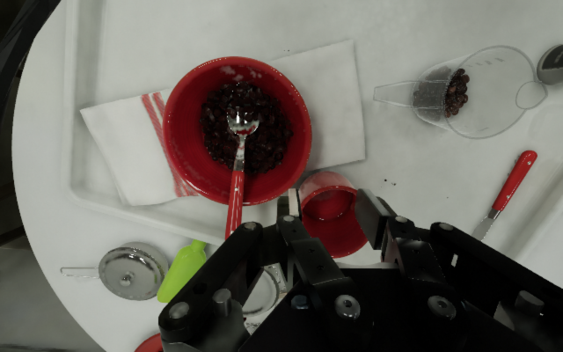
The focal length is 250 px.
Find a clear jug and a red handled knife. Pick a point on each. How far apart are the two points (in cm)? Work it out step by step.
Clear jug: pixel (499, 71), depth ≈ 25.3 cm
Red handled knife: pixel (519, 170), depth ≈ 32.5 cm
Difference across the image ≈ 13.3 cm
Depth difference = 32.5 - 25.3 = 7.2 cm
Distance = sqrt(difference across the image^2 + depth difference^2) = sqrt(13.3^2 + 7.2^2) = 15.1 cm
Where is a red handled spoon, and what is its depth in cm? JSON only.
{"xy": [234, 202], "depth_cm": 28.8}
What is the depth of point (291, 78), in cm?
30.3
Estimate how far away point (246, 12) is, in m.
0.29
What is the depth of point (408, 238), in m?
0.11
